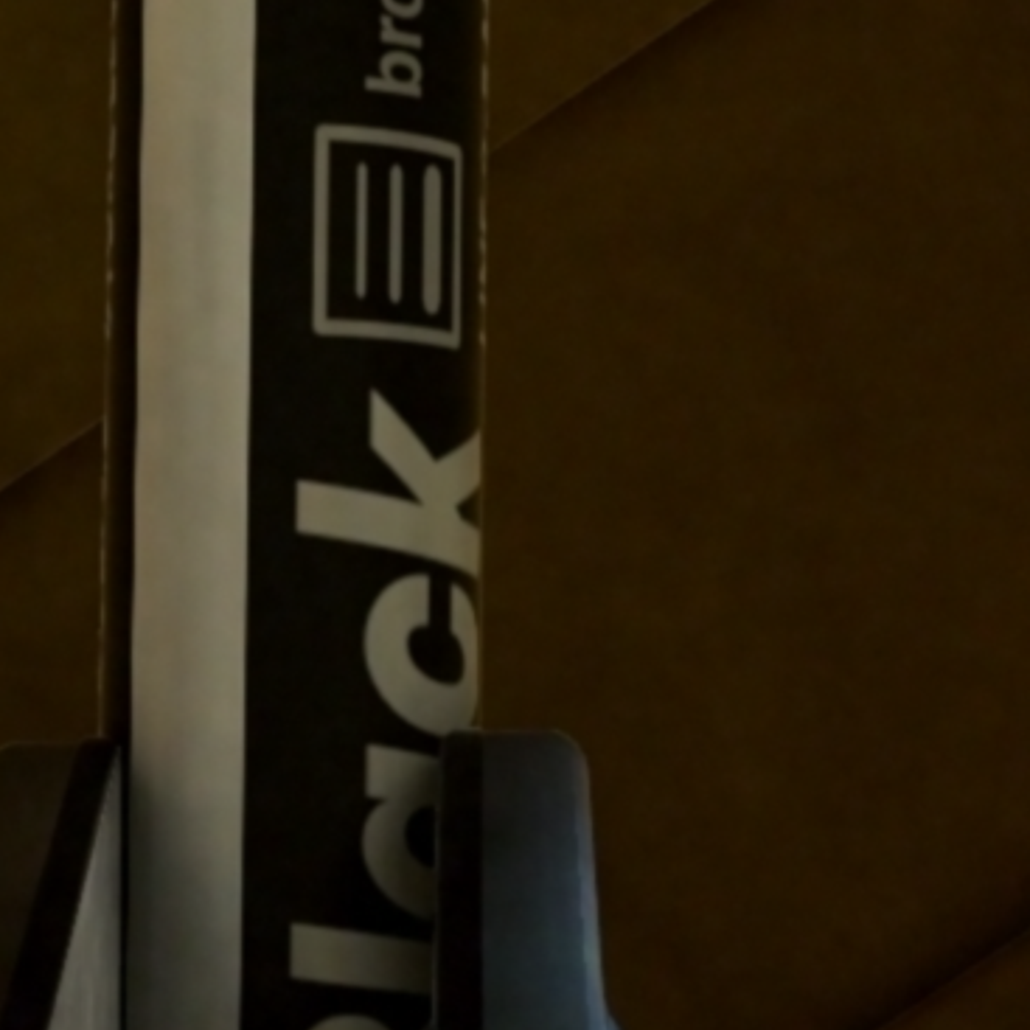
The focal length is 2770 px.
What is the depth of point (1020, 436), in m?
0.25
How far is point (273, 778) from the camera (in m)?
0.12
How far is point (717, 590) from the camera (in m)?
0.25
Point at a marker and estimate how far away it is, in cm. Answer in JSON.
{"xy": [366, 559], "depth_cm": 12.2}
